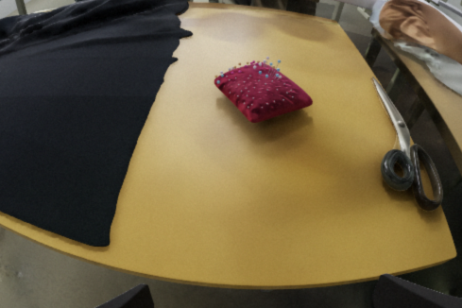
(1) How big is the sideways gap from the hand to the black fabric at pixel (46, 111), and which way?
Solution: left 26.7 centimeters
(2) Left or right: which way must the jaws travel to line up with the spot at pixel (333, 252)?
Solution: right
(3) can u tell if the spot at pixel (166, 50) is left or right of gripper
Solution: left
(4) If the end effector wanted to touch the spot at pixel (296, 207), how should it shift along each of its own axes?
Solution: right 3.6 centimeters, down 2.5 centimeters, forward 13.1 centimeters
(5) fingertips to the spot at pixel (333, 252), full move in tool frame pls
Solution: right 6.5 centimeters, down 5.5 centimeters, forward 9.9 centimeters
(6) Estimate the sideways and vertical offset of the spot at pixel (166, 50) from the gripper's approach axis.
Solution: left 13.5 centimeters, up 14.6 centimeters
